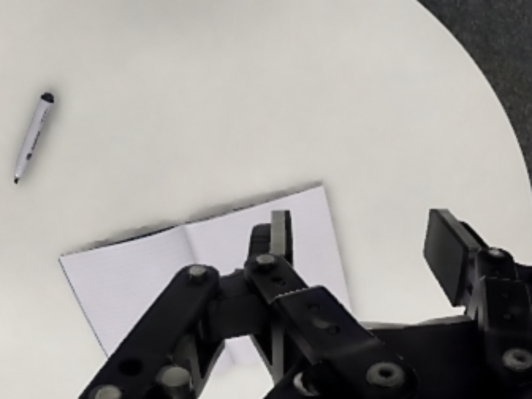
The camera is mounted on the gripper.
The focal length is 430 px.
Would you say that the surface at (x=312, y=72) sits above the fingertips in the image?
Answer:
Yes.
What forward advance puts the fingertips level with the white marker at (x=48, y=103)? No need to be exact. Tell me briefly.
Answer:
The white marker at (x=48, y=103): 29 cm.
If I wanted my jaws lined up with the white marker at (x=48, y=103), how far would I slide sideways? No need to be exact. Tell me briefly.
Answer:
About 29 cm left.
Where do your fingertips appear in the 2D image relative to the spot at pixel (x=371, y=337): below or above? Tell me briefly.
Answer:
The fingertips appear above the spot at pixel (x=371, y=337) in the 2D image.
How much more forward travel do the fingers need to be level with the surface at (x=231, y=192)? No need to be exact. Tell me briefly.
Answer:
33 cm along the approach axis.
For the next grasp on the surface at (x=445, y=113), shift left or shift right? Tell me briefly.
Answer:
right
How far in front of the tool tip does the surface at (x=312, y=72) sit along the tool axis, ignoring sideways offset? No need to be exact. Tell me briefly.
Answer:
About 34 cm along the axis.
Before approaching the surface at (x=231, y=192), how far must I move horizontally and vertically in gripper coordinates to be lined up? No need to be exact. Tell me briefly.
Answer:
The gripper should go 9 cm left and 10 cm down.
